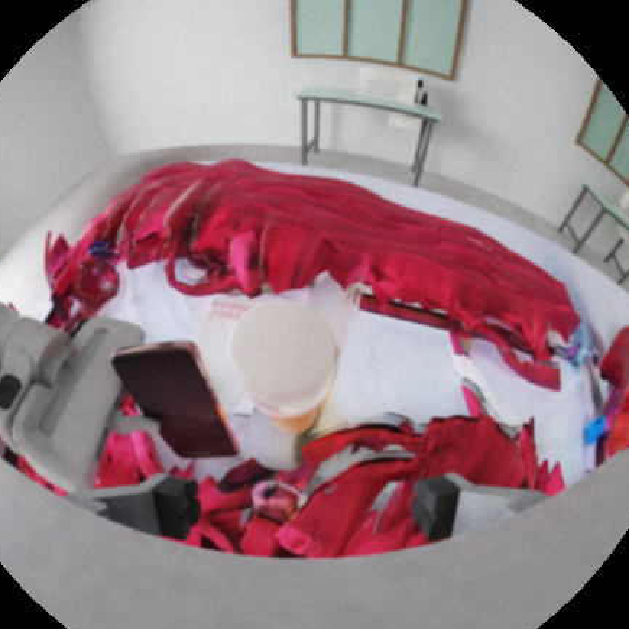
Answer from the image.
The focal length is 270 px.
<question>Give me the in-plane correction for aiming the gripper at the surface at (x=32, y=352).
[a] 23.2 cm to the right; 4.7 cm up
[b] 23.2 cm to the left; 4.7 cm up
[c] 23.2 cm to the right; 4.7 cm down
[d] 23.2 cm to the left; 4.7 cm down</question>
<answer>[b] 23.2 cm to the left; 4.7 cm up</answer>
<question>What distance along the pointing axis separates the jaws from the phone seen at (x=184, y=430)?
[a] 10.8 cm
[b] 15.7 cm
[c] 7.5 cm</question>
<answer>[b] 15.7 cm</answer>
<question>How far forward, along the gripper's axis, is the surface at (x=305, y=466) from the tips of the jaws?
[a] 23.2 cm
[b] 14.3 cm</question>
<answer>[a] 23.2 cm</answer>
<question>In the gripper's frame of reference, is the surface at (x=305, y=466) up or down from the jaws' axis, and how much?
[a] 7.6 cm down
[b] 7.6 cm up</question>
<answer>[a] 7.6 cm down</answer>
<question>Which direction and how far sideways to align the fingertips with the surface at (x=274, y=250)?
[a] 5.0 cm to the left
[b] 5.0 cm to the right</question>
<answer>[a] 5.0 cm to the left</answer>
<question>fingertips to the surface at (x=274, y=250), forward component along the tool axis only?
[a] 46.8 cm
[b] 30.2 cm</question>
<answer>[b] 30.2 cm</answer>
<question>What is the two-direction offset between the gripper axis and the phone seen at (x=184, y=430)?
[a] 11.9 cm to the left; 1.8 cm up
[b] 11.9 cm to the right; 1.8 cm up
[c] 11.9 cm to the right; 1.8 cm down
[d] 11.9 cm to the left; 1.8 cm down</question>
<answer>[d] 11.9 cm to the left; 1.8 cm down</answer>
